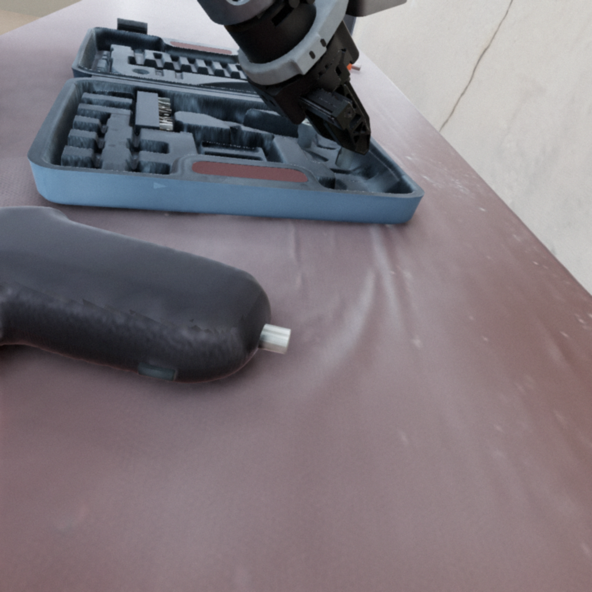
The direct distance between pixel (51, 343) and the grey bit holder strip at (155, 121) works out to 234mm.
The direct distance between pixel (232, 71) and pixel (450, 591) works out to 528mm.
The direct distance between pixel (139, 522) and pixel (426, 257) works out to 232mm.
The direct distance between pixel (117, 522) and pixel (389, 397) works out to 115mm.
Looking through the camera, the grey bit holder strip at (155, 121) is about 344mm away.
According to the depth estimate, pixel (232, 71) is 522mm from the camera.
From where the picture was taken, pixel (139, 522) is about 139mm away.
